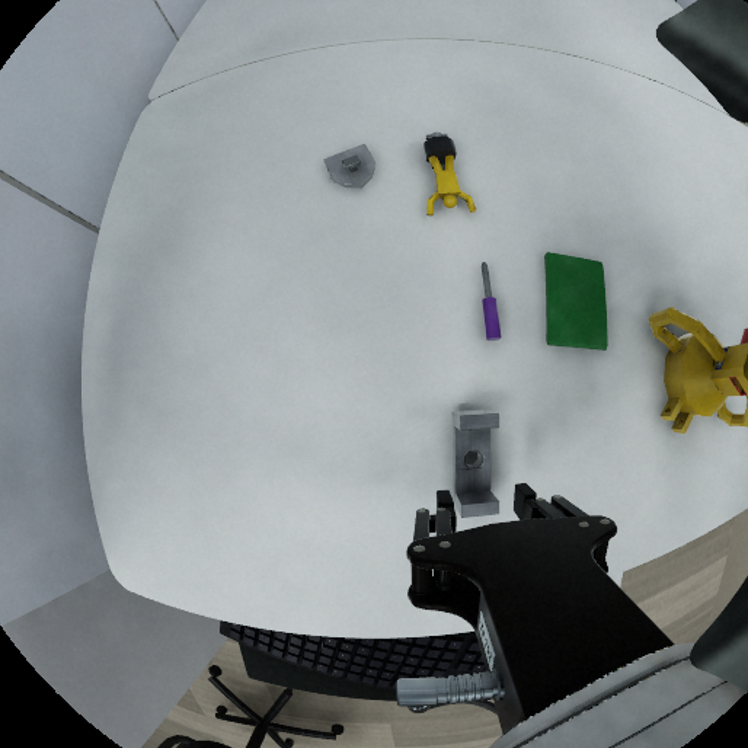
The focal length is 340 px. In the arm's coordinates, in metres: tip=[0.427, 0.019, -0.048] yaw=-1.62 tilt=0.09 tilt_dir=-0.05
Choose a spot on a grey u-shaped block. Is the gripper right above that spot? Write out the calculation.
Grey u-shaped block: pixel (476, 476)
Where the gripper would land: (473, 489)
Error right in the image ≈ 0.002 m
Error up in the image ≈ 0.009 m
Image right, in the arm's axes = (cos(yaw), sin(yaw)) = (cos(-1.62), sin(-1.62)) = (-0.049, -0.999)
Image up, in the arm's axes = (-sin(yaw), cos(yaw)) = (0.999, -0.049)
Move = error right × image right + error up × image up = 0.002 × (-0.049, -0.999) + 0.009 × (0.999, -0.049) = (0.009, -0.002) m
New position = tip + move = (0.427, 0.019) + (0.009, -0.002) = (0.436, 0.017) m
Distance to move = √(0.009² + (-0.002)²) = 0.009 m
Lined up (within 0.02 m)? 0.009 < 0.02, so yes
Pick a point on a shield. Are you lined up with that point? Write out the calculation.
Shield: pixel (351, 172)
Where the gripper would land: (473, 489)
Error right in the image ≈ -0.082 m
Error up in the image ≈ 0.239 m
Image right, in the arm's axes = (cos(yaw), sin(yaw)) = (cos(-1.62), sin(-1.62)) = (-0.049, -0.999)
Image up, in the arm's axes = (-sin(yaw), cos(yaw)) = (0.999, -0.049)
Move = error right × image right + error up × image up = -0.082 × (-0.049, -0.999) + 0.239 × (0.999, -0.049) = (0.243, 0.070) m
New position = tip + move = (0.427, 0.019) + (0.243, 0.070) = (0.670, 0.089) m
Distance to move = √(0.243² + 0.070²) = 0.253 m
Lined up (within 0.02 m)? 0.253 ≥ 0.02, so no
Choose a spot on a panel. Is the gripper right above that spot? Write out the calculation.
Panel: pixel (578, 307)
Where the gripper would land: (473, 489)
Error right in the image ≈ 0.088 m
Error up in the image ≈ 0.123 m
Image right, in the arm's axes = (cos(yaw), sin(yaw)) = (cos(-1.62), sin(-1.62)) = (-0.049, -0.999)
Image up, in the arm's axes = (-sin(yaw), cos(yaw)) = (0.999, -0.049)
Move = error right × image right + error up × image up = 0.088 × (-0.049, -0.999) + 0.123 × (0.999, -0.049) = (0.119, -0.094) m
New position = tip + move = (0.427, 0.019) + (0.119, -0.094) = (0.546, -0.075) m
Distance to move = √(0.119² + (-0.094)²) = 0.152 m
Lined up (within 0.02 m)? 0.152 ≥ 0.02, so no
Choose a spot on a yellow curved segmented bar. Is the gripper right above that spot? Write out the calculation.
Yellow curved segmented bar: pixel (670, 313)
Where the gripper would land: (473, 489)
Error right in the image ≈ 0.156 m
Error up in the image ≈ 0.113 m
Image right, in the arm's axes = (cos(yaw), sin(yaw)) = (cos(-1.62), sin(-1.62)) = (-0.049, -0.999)
Image up, in the arm's axes = (-sin(yaw), cos(yaw)) = (0.999, -0.049)
Move = error right × image right + error up × image up = 0.156 × (-0.049, -0.999) + 0.113 × (0.999, -0.049) = (0.105, -0.161) m
New position = tip + move = (0.427, 0.019) + (0.105, -0.161) = (0.532, -0.142) m
Distance to move = √(0.105² + (-0.161)²) = 0.192 m
Lined up (within 0.02 m)? 0.192 ≥ 0.02, so no
